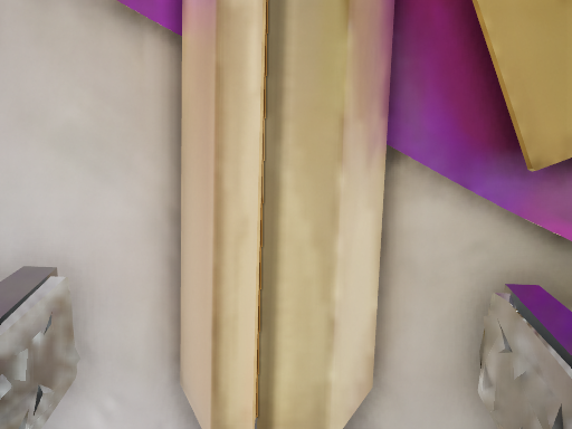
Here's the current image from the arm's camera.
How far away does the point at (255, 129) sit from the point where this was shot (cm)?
The distance from the camera to the point at (255, 129) is 6.8 cm.
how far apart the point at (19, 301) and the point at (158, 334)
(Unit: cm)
The actual distance between the point at (19, 301) and the point at (158, 334) is close to 3.6 cm.
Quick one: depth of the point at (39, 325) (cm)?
Measured from the camera, the point at (39, 325) is 6.1 cm away.
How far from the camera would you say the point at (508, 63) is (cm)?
The depth of the point at (508, 63) is 6.6 cm.
